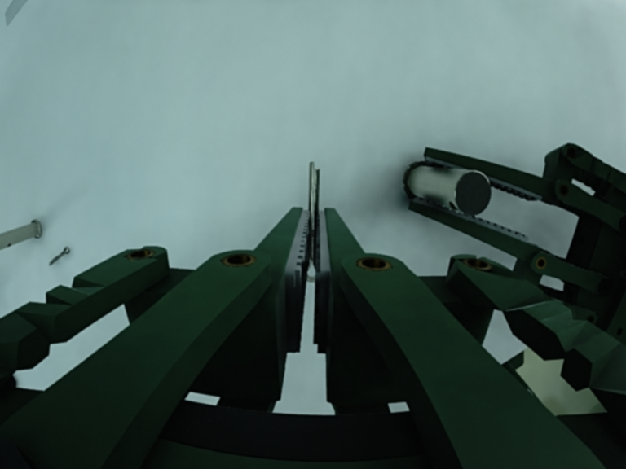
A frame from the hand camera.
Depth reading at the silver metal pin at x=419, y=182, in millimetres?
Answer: 146
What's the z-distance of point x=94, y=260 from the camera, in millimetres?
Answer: 185
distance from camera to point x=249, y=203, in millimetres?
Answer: 173
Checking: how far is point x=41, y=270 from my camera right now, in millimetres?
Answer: 189
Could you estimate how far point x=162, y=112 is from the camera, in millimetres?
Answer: 158
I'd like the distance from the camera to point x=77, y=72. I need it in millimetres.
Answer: 146
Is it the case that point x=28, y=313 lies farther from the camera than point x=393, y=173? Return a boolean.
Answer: false
